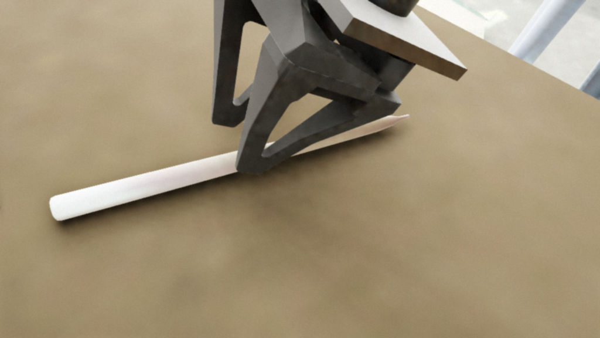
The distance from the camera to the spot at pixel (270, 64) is 16.8 centimeters.
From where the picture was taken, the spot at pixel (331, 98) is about 19.5 centimeters away.
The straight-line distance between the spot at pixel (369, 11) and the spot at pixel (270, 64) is 3.9 centimeters.
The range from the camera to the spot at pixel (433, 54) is 16.4 centimeters.
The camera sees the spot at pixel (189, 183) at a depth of 23.3 centimeters.
